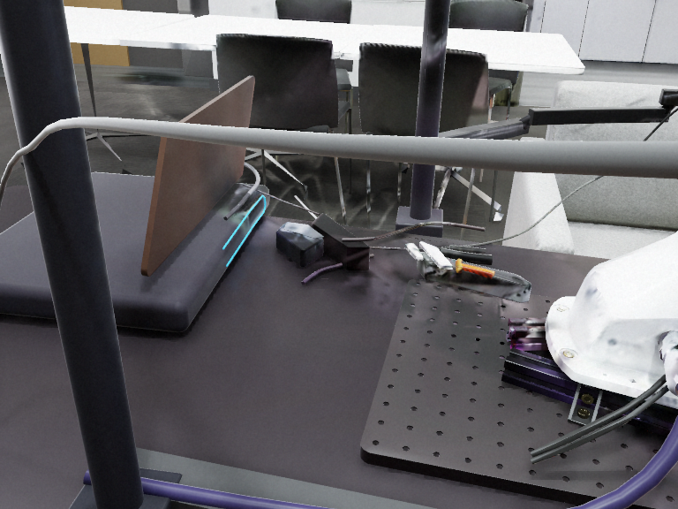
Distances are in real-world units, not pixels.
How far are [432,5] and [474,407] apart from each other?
0.521 metres

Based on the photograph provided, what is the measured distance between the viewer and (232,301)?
29.45 inches

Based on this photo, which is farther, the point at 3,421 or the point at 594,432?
the point at 3,421

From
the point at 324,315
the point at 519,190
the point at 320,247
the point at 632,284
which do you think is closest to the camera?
the point at 632,284

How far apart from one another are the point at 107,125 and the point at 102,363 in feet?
0.853

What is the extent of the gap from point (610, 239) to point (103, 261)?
158.0cm

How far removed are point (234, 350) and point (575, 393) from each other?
0.337 meters

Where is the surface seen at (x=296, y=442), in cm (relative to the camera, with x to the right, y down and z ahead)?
(-3.7, 16.2, 54.4)

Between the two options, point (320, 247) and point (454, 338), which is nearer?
point (454, 338)

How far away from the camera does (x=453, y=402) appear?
1.892ft

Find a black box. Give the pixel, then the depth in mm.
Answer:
[343,251], 816 mm

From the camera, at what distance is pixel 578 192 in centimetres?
176.2

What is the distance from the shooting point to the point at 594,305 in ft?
1.839

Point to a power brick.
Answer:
(308, 241)

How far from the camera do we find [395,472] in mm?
516

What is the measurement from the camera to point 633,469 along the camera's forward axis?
0.508 m

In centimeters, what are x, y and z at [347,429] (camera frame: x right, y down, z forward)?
(0.7, 15.5, 56.0)

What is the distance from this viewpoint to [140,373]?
24.55 inches

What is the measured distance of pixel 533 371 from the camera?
58.1 cm
